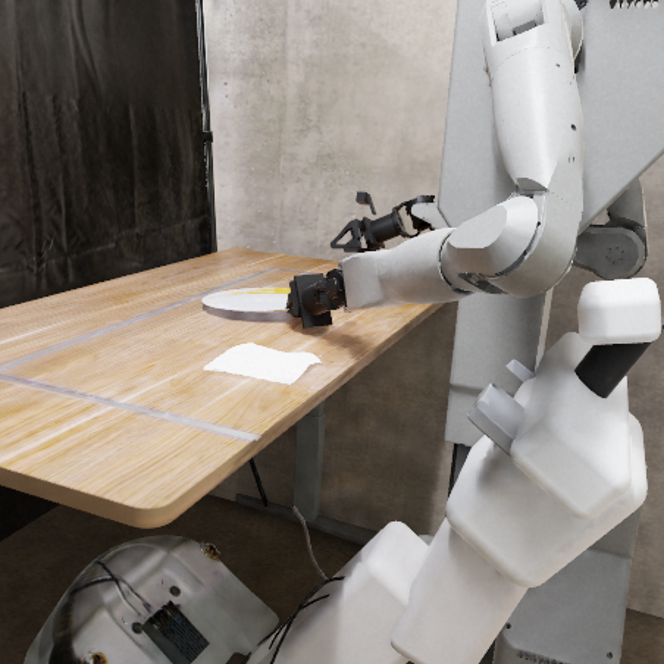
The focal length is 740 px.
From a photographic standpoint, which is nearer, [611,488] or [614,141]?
[611,488]

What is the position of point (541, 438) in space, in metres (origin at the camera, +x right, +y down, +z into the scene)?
(0.296, 0.151, 1.068)

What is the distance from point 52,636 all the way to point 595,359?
1.257m

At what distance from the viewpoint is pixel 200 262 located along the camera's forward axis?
2070 mm

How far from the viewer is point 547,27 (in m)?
1.066

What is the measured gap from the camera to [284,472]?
2.436 m

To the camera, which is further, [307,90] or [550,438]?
[307,90]

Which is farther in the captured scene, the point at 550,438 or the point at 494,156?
the point at 494,156

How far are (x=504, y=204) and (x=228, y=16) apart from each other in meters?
1.559

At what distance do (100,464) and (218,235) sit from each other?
1577mm

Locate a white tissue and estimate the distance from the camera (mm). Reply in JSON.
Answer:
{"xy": [259, 360], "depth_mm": 1224}

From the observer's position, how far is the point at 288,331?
1437mm

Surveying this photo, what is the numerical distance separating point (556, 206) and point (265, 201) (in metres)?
1.452

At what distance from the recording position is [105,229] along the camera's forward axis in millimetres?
1756

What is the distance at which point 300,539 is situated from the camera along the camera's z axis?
2332mm

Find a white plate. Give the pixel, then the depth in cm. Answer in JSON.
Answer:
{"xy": [254, 301], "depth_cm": 163.1}

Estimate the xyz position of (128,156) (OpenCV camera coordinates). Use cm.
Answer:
(-50.2, -43.2, 182.2)

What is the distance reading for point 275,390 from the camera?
1116 millimetres

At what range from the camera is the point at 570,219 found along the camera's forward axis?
92.1 centimetres
